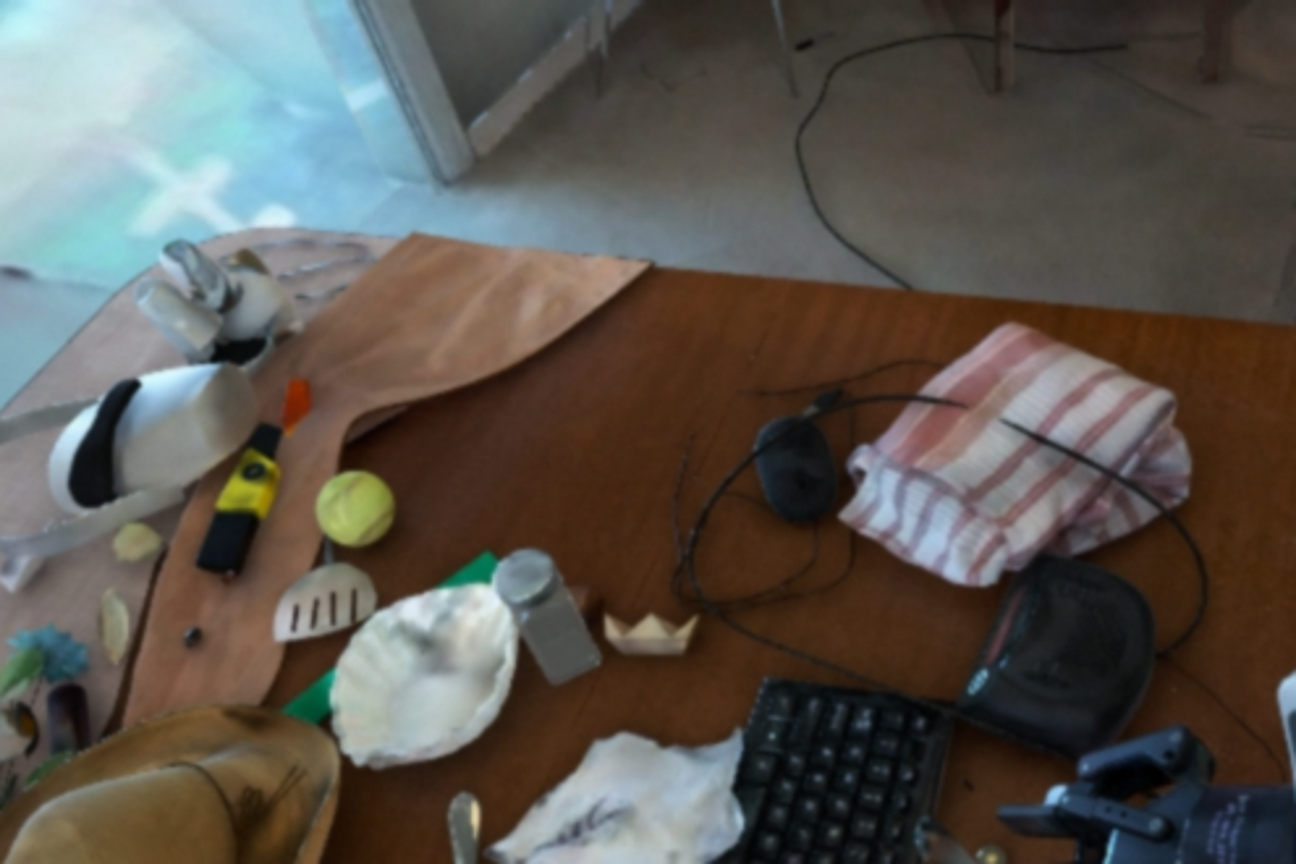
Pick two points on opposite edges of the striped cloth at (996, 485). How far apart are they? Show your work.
Physical size: about 21.4 cm
Edge pixels: (900, 559), (1136, 379)
Apparent size = sqrt((1136 - 900)^2 + (559 - 379)^2) = 297 px
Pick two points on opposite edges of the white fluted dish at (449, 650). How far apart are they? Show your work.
Physical size: about 14.3 cm
Edge pixels: (330, 705), (518, 648)
Apparent size = sqrt((518 - 330)^2 + (705 - 648)^2) = 196 px
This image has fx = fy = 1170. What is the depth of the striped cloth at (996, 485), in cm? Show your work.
Depth = focal length * physical size / apparent size = 1170 * 21.4 / 297 = 84.3 cm
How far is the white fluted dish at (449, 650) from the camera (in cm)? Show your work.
Depth = focal length * physical size / apparent size = 1170 * 14.3 / 196 = 85.4 cm
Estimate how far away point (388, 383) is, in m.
1.094
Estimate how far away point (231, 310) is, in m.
1.161
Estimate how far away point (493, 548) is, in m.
0.968
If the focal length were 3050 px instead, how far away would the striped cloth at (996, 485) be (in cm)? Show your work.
Depth = focal length * physical size / apparent size = 3050 * 21.4 / 297 = 219.8 cm
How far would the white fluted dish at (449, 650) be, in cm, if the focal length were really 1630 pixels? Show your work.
Depth = focal length * physical size / apparent size = 1630 * 14.3 / 196 = 118.9 cm
